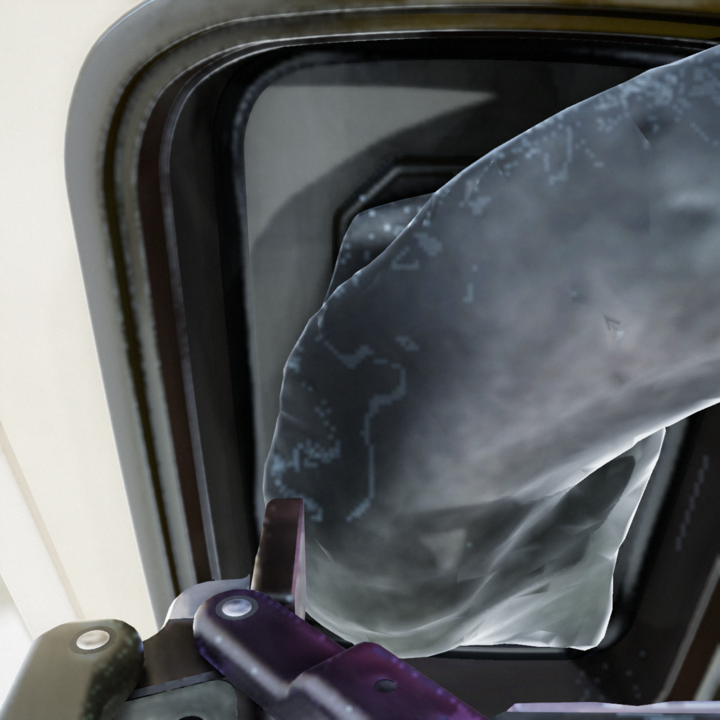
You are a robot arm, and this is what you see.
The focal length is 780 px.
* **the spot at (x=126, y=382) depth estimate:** 15.3 centimeters
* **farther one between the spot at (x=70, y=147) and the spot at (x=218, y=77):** The spot at (x=218, y=77)
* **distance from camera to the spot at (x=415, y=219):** 12.9 centimeters
